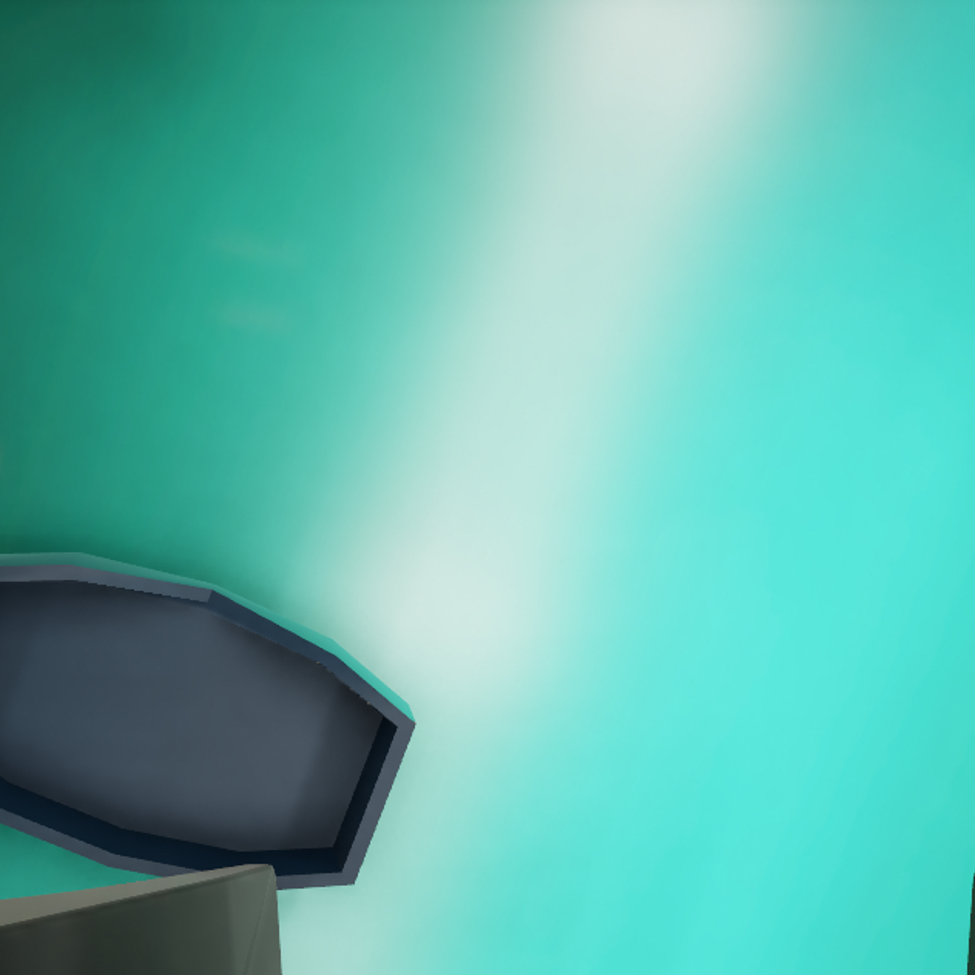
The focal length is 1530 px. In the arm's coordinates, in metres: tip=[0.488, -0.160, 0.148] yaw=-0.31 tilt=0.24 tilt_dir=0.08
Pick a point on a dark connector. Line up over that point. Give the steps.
Dark connector: pixel (283, 765)
Spot straight below the gripper: (528, 773)
Gap right in the image ≈ -0.031 m
Gap up in the image ≈ 0.008 m
Image right, in the arm's axes = (cos(yaw), sin(yaw)) = (cos(-0.31), sin(-0.31)) = (0.952, -0.305)
Image up, in the arm's axes = (-sin(yaw), cos(yaw)) = (0.305, 0.952)
Move = gap right × image right + gap up × image up = -0.031 × (0.952, -0.305) + 0.008 × (0.305, 0.952) = (-0.027, 0.017) m
Goal = tip + move = (0.488, -0.160) + (-0.027, 0.017) = (0.461, -0.143) m
Distance to move = √((-0.027)² + 0.017²) = 0.032 m
Lined up already (within 0.02 m)? 0.032 ≥ 0.02, so no
